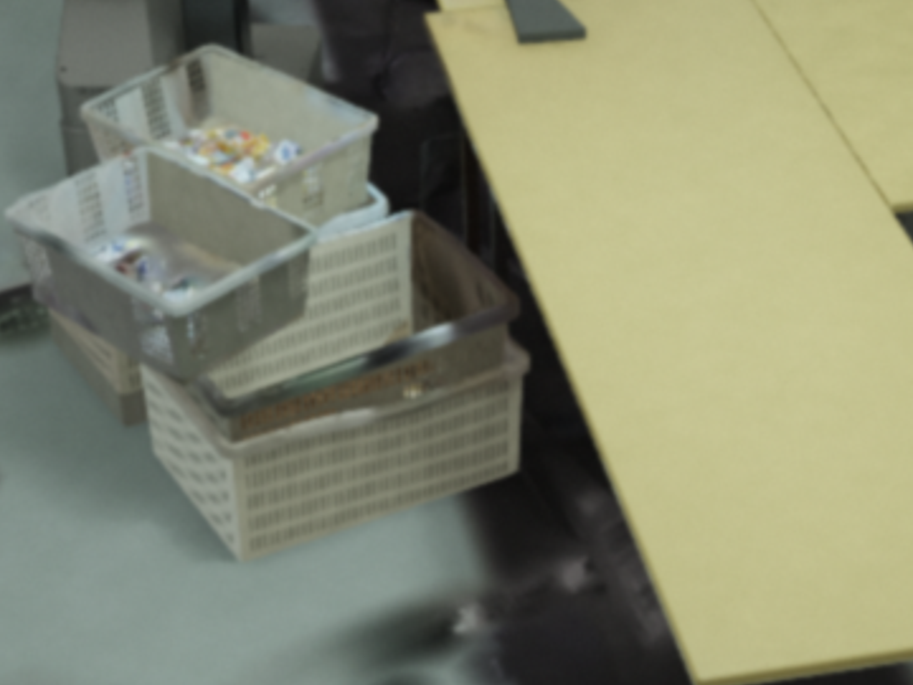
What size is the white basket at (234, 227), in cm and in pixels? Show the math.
Physical span ≈ 52.1 cm
Edges: (32, 195), (281, 323)
Span in pixels = sqrt((281 - 32)^2 + (323 - 195)^2) = 280 px
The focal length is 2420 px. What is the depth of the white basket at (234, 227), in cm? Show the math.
Distance from the camera = focal length * physical span / span in pixels = 2420 * 52.1 / 280 = 450.3 cm
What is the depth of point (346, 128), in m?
4.596
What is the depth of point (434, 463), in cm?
436.5
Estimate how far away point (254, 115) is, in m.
4.766
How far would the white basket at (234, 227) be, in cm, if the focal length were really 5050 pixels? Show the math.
Distance from the camera = focal length * physical span / span in pixels = 5050 * 52.1 / 280 = 939.7 cm
